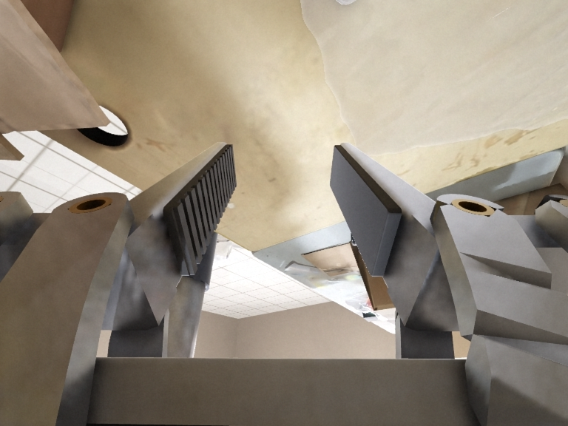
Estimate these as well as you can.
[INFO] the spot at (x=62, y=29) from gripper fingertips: 24.3cm.
